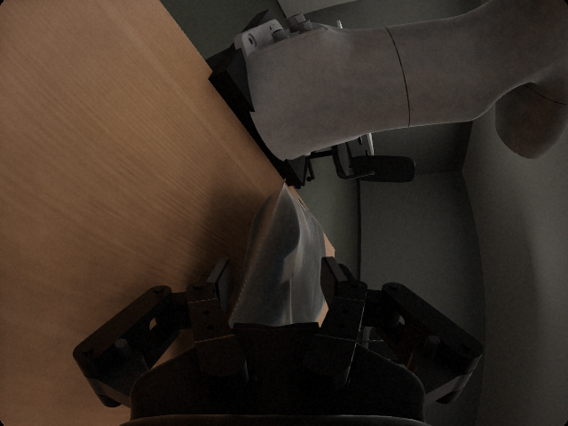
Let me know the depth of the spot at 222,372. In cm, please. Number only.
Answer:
4.8
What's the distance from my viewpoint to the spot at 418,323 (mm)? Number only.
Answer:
74
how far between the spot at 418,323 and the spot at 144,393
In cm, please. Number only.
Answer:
9.2
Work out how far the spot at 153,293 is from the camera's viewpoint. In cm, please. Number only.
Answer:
9.5
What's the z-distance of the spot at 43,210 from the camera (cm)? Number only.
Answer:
6.9
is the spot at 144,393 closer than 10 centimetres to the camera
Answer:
yes
